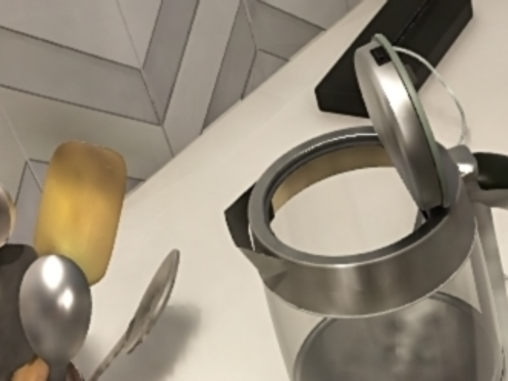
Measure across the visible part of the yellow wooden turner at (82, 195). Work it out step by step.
Actual size ≈ 7.8 cm
Endpoints: (70, 257), (94, 144)
Size in pixels = √((94 - 70)² + (257 - 144)²) = 116 px
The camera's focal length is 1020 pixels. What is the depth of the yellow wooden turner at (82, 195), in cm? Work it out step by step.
Distance from the camera = focal length · actual size / size in pixels = 1020 · 7.8 / 116 = 68.6 cm
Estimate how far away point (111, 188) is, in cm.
67.8
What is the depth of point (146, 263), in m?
0.961
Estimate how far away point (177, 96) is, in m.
1.042
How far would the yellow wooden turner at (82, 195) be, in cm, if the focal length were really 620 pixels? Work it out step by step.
Distance from the camera = focal length · actual size / size in pixels = 620 · 7.8 / 116 = 41.7 cm
